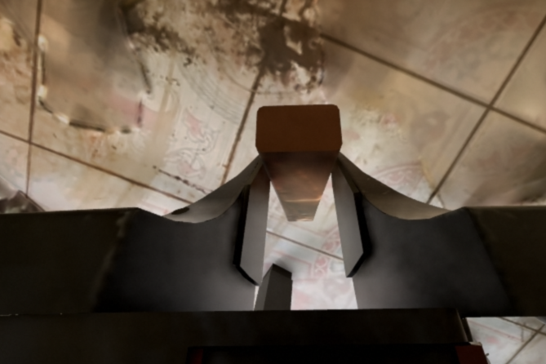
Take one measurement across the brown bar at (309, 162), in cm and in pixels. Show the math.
True span ≈ 3.4 cm
Edge pixels: (263, 164), (335, 162)
Span in pixels = √((335 - 263)² + (164 - 162)²) = 72 px
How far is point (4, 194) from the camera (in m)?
0.399
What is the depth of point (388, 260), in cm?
6.4
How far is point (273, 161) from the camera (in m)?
0.114
